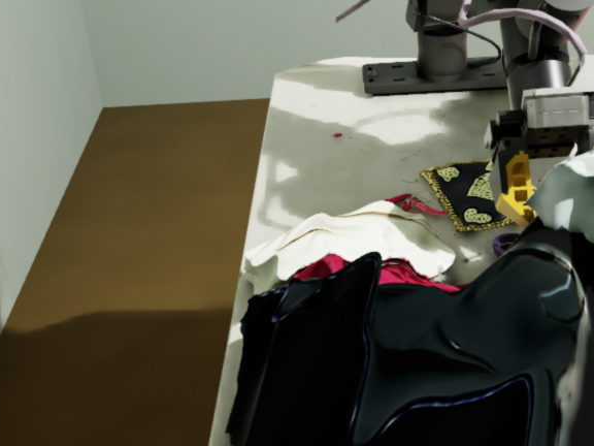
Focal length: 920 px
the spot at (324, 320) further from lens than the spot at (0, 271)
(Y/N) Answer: N
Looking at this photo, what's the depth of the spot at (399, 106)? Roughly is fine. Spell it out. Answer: four feet
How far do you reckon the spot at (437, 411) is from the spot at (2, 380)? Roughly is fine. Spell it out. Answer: five feet
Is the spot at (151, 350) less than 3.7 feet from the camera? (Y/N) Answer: N
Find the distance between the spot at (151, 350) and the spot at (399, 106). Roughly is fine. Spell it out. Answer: three feet
